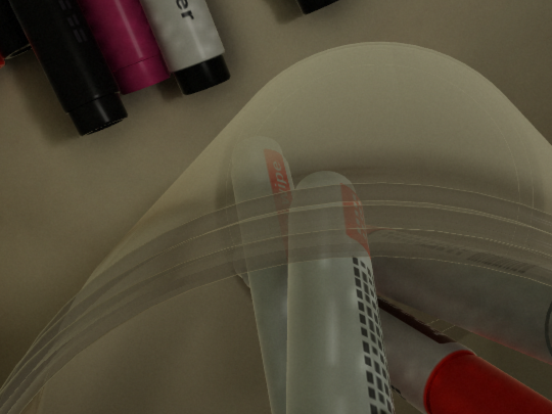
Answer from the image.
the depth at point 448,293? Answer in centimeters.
16
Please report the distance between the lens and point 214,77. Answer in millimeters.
226
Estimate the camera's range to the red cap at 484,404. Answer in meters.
0.15
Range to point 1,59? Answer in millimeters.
239
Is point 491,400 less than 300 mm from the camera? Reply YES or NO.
YES.
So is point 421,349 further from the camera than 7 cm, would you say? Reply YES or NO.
YES.
